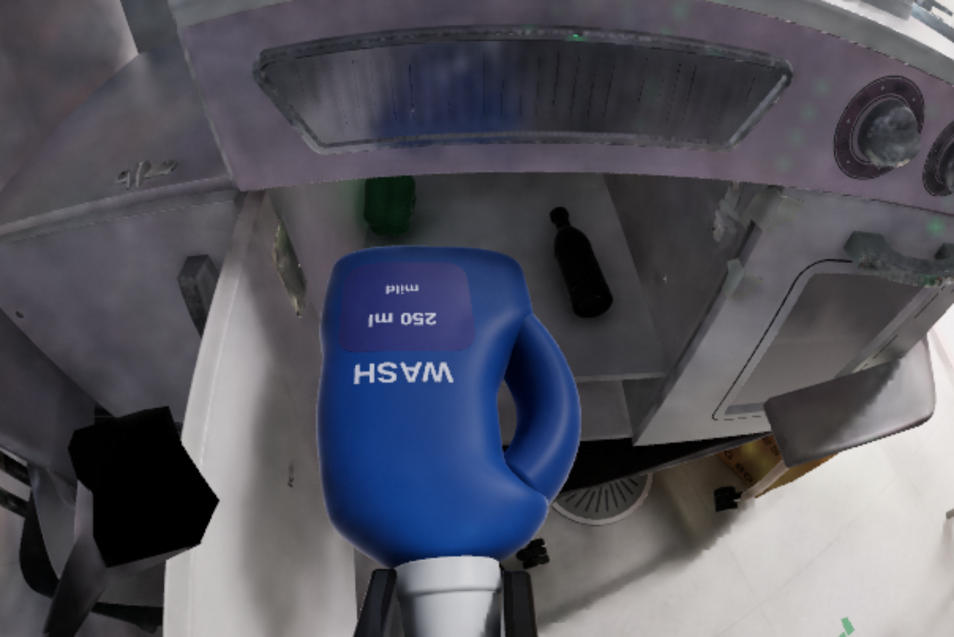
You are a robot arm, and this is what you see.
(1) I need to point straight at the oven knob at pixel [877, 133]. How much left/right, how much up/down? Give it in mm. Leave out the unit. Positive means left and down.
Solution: [-178, -137]
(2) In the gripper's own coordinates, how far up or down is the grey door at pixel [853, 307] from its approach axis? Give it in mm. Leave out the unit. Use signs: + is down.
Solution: -40
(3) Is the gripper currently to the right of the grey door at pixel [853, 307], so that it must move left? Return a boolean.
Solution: False
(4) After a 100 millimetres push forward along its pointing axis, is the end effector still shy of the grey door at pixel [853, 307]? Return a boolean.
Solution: True
